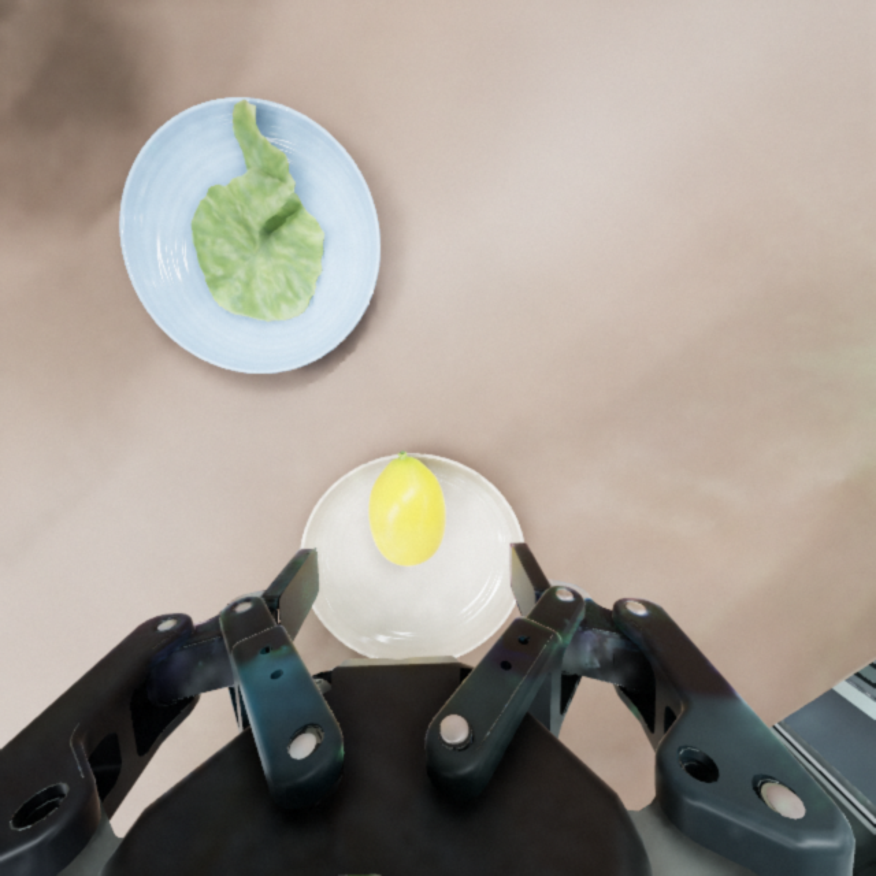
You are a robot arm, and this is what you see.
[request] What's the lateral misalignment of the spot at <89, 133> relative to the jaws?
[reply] Left by 10.7 inches.
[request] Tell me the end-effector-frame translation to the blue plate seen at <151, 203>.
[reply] Left by 8.5 inches / up by 8.9 inches / forward by 5.4 inches.
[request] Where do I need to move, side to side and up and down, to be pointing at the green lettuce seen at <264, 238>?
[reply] Left by 5.2 inches / up by 8.0 inches.
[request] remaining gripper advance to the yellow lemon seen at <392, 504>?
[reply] 3.4 inches.
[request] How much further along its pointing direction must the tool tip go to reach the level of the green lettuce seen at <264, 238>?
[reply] 5.8 inches.
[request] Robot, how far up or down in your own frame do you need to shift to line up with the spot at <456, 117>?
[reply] Up by 11.8 inches.
